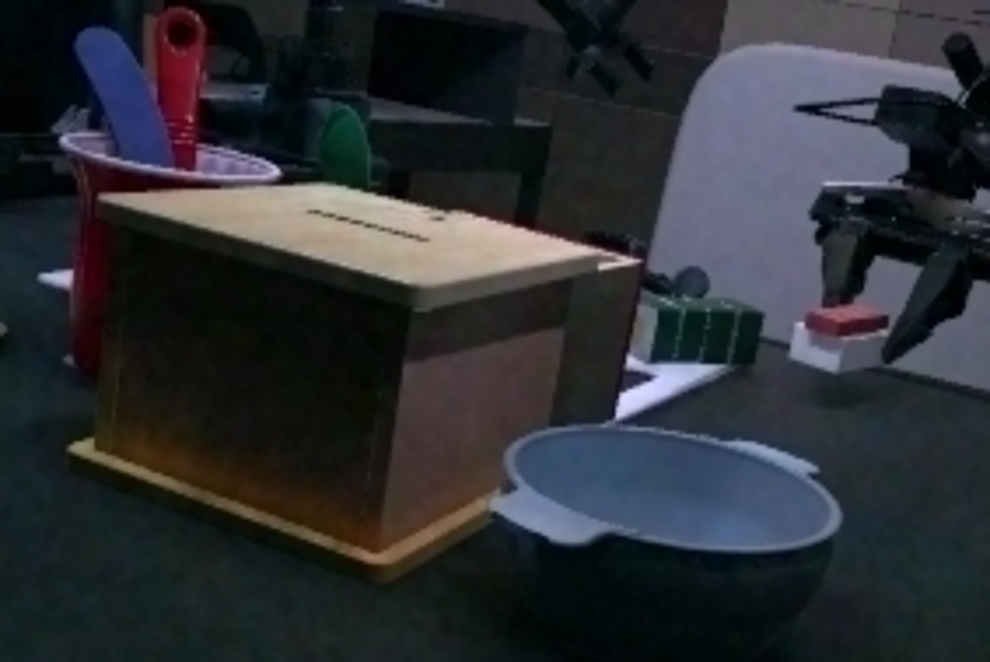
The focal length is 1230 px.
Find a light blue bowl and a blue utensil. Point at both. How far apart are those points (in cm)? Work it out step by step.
Light blue bowl: at (736, 527), depth ≈ 48.1 cm
Blue utensil: at (131, 85), depth ≈ 60.4 cm
Gap across the image ≈ 34.5 cm
Depth gap = 60.4 - 48.1 = 12.3 cm
Distance = √(gap across the image² + depth gap²) = √(34.5² + 12.3²) = 36.6 cm
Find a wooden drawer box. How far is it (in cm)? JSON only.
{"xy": [232, 309], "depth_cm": 44.5}
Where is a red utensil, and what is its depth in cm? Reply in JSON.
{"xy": [183, 71], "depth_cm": 62.8}
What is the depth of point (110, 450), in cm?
48.0
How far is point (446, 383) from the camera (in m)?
0.450
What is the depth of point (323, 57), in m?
1.333
